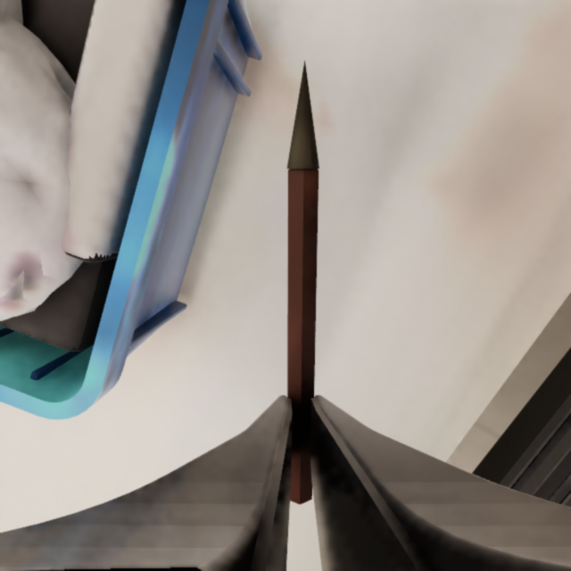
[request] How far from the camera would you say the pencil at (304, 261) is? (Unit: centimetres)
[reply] 8.9 centimetres
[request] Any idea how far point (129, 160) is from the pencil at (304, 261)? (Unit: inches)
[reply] 2.7 inches
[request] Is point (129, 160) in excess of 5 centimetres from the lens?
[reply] yes
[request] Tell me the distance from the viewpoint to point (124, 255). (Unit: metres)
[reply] 0.129 metres
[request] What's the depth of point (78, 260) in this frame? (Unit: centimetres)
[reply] 13.6 centimetres
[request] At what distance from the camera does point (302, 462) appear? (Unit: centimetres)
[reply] 10.1 centimetres
